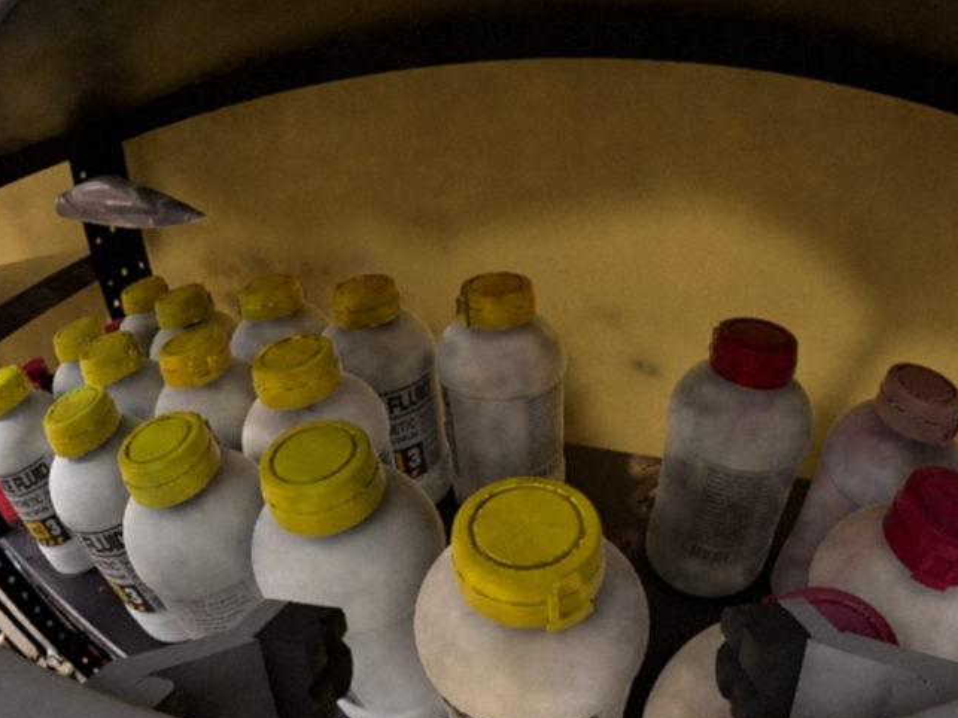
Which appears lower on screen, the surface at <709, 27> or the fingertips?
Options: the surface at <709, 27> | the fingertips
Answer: the fingertips
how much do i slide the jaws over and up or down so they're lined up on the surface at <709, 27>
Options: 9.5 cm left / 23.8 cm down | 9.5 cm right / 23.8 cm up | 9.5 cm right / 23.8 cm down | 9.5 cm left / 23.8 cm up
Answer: 9.5 cm right / 23.8 cm up
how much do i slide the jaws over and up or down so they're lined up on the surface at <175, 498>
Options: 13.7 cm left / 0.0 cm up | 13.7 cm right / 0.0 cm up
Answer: 13.7 cm left / 0.0 cm up
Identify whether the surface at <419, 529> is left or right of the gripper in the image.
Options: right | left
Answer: left
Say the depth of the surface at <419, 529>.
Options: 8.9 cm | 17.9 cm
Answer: 17.9 cm
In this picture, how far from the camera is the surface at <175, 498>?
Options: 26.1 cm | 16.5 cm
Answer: 16.5 cm
